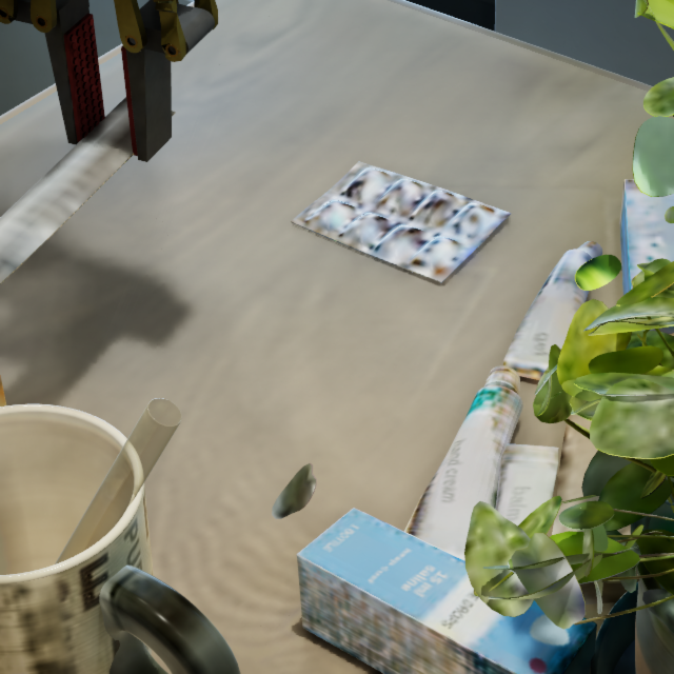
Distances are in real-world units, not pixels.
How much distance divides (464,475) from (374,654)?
10.8cm

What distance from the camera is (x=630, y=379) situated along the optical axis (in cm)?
54.0

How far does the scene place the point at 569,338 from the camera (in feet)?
2.042

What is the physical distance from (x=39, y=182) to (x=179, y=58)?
0.287 feet

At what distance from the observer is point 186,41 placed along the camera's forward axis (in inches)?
31.47

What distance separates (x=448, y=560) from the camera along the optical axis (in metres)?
0.748

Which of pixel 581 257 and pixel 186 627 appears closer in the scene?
pixel 186 627

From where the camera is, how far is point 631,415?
21.05 inches

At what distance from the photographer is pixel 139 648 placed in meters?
0.676

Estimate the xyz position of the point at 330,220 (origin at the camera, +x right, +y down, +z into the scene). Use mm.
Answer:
(-4, -61, 998)

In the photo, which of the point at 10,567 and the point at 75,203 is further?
the point at 75,203

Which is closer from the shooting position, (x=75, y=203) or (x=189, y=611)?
(x=189, y=611)

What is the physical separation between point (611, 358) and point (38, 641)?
22.0 centimetres

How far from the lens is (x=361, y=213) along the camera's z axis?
100.9 cm

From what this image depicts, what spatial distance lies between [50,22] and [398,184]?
0.259 meters

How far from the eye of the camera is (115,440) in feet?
2.227

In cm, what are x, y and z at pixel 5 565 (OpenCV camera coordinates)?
(-12.8, 8.8, 73.1)
